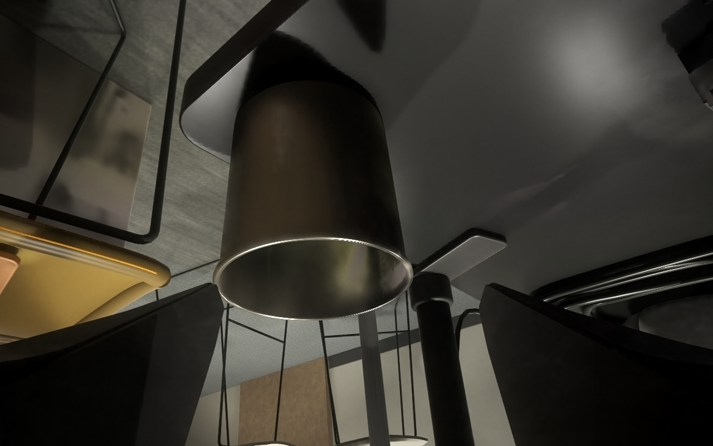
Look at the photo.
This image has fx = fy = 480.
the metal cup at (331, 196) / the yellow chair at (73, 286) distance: 21 in.
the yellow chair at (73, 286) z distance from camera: 22 in.
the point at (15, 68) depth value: 40 in.
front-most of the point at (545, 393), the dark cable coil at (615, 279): The point at (545, 393).
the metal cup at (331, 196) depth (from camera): 6 in.
